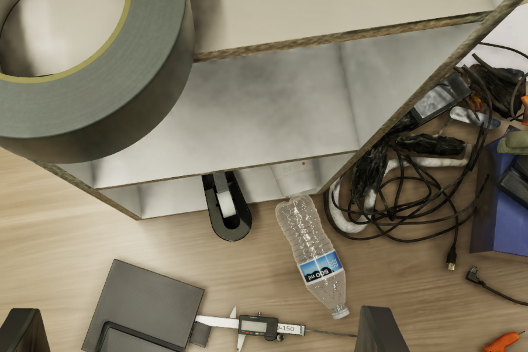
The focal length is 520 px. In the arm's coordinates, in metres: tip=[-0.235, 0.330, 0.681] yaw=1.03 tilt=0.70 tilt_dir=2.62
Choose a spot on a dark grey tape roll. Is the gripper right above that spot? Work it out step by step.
Dark grey tape roll: pixel (57, 115)
Going straight down, the gripper lands at: (228, 279)
Offset right in the picture: about -0.063 m
Offset up in the picture: about 0.070 m
Picture right, in the arm's axes = (cos(yaw), sin(yaw)) = (cos(1.03), sin(1.03)) = (0.515, 0.857)
Picture up, in the arm's axes = (-sin(yaw), cos(yaw)) = (-0.857, 0.515)
Move = offset right * picture right + offset up * picture up = -0.063 * (0.515, 0.857) + 0.070 * (-0.857, 0.515) = (-0.092, -0.018) m
New position = tip + move = (-0.235, 0.330) + (-0.092, -0.018) = (-0.327, 0.312) m
Length of the move = sqrt((-0.092)^2 + (-0.018)^2) = 0.094 m
Lined up (within 0.02 m)? 0.094 >= 0.02, so no
